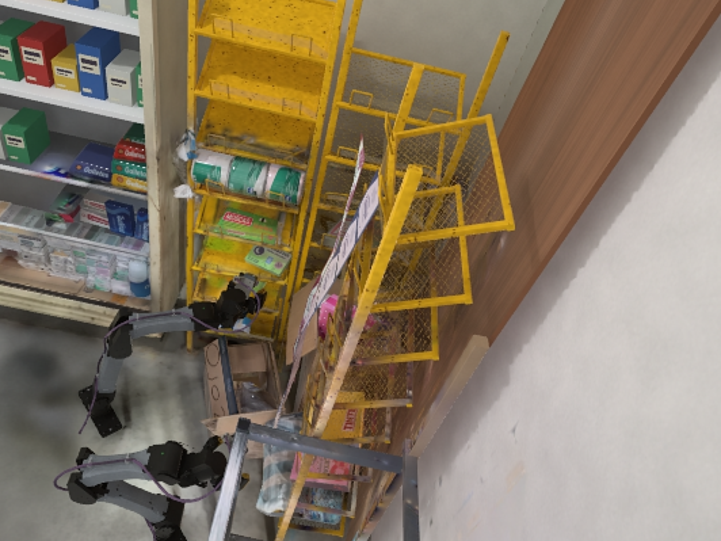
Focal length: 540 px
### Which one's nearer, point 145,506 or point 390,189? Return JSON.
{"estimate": "point 390,189"}

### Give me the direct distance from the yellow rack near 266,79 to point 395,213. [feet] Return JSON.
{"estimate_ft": 3}

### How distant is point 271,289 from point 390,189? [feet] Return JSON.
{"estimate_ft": 4}

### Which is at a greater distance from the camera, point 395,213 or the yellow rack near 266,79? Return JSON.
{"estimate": "yellow rack near 266,79"}

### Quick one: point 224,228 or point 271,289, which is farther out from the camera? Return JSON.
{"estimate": "point 271,289"}

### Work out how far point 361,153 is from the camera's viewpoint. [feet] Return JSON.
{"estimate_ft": 3}

